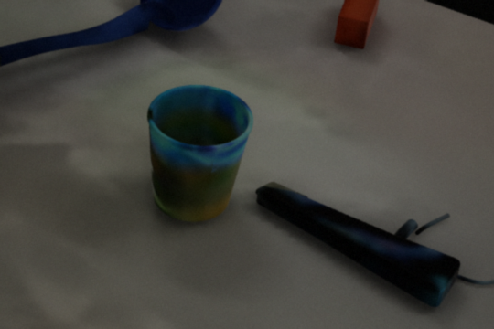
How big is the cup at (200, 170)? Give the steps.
Physical size ~ 9.6 cm
Endpoints: (200, 85), (200, 220)
Apparent size = 220 - 85 = 135 px
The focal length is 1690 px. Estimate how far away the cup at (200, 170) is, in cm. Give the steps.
Distance = focal length * physical size / apparent size = 1690 * 9.6 / 135 = 120.2 cm
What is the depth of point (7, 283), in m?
1.122
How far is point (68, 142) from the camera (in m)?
1.250
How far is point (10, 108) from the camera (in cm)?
127.4
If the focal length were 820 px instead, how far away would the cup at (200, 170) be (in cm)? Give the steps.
Distance = focal length * physical size / apparent size = 820 * 9.6 / 135 = 58.3 cm
